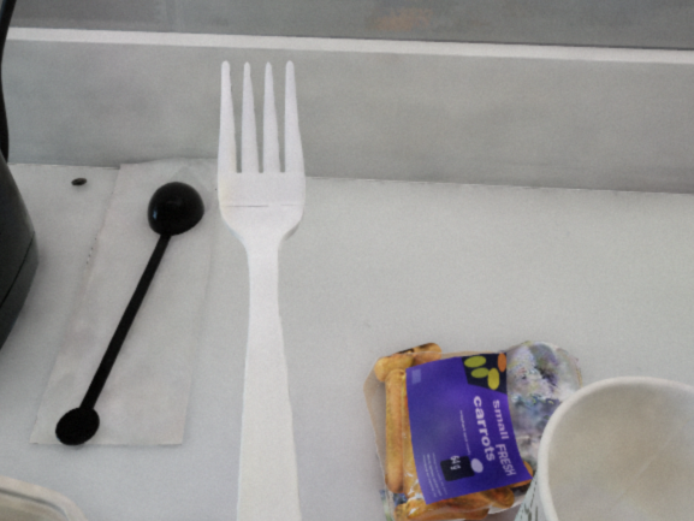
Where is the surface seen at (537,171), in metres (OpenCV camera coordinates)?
(0.141, -0.066, 0.460)

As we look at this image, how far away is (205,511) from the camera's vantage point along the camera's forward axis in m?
0.271

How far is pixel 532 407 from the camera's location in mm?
322

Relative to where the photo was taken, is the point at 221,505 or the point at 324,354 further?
the point at 324,354

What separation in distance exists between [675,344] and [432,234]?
6.42 inches

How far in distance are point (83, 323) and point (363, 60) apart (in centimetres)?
24.8

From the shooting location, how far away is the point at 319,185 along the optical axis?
1.489 feet

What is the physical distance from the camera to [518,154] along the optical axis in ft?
1.472

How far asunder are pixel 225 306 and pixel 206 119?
149 millimetres

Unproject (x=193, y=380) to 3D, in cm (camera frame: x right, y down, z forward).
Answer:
(-8.9, 6.9, 32.2)

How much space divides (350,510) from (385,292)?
0.145 metres

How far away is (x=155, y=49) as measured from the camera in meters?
0.386

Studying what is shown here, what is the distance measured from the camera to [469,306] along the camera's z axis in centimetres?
37.8

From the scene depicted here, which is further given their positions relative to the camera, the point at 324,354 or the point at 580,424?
the point at 324,354

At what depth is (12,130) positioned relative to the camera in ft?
1.405

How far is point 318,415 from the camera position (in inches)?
12.32
